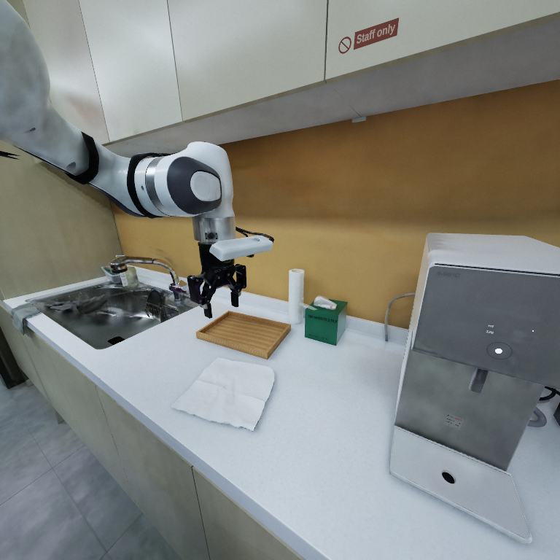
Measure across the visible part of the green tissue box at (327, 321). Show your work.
Real size ≈ 15.2 cm
Opposite edges: (304, 320), (345, 323)
Apparent size = √((345 − 304)² + (323 − 320)²) = 41 px
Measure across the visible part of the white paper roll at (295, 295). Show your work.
Real size ≈ 22.0 cm
Opposite edges: (295, 324), (296, 269)
Apparent size = √((296 − 295)² + (324 − 269)²) = 55 px
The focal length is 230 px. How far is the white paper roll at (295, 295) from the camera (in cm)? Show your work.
Depth = focal length × real size / apparent size = 230 × 22.0 / 55 = 92.0 cm
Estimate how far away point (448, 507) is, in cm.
36.1
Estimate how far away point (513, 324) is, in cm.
25.8
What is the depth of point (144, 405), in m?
0.55
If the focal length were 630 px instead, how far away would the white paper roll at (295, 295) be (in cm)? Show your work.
Depth = focal length × real size / apparent size = 630 × 22.0 / 55 = 252.0 cm
